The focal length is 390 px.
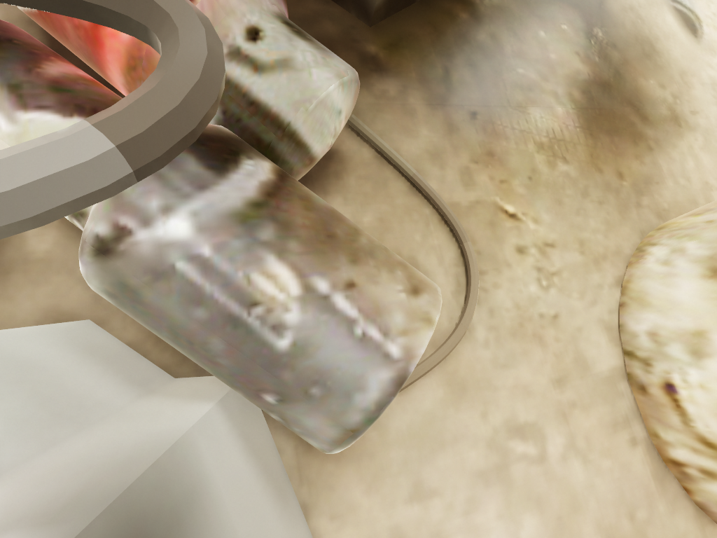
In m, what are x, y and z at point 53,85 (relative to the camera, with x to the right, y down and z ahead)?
(-0.081, -0.049, 0.102)

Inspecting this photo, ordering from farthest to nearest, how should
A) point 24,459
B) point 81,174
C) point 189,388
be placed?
point 189,388 → point 24,459 → point 81,174

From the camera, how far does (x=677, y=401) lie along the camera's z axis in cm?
16.7

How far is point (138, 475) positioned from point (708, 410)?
0.664 feet

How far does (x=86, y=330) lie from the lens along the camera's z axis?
0.405ft

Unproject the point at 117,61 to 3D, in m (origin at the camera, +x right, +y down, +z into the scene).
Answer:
(-0.073, -0.063, 0.117)

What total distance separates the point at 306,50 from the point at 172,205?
65 mm

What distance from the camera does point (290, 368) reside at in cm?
9.2

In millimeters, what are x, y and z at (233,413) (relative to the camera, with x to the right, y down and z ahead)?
(-36, 42, 111)

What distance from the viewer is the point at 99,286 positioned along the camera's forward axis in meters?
0.099

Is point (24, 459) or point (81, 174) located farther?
point (24, 459)

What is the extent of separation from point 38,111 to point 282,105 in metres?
0.062

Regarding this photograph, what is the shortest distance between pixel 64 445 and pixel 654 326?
8.61 inches

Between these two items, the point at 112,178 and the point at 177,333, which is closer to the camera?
the point at 112,178

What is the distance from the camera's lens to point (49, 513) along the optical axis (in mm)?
51

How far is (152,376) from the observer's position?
124mm

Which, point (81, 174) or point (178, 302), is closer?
point (81, 174)

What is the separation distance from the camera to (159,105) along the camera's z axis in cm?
4.3

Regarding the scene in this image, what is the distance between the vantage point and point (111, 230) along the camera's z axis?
89 mm

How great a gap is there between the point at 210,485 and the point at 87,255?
0.200 feet

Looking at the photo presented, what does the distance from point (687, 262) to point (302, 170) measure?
17.6 cm

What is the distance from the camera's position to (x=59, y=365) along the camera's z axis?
98 mm

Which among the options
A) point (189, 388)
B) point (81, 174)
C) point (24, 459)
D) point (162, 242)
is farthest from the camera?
point (189, 388)
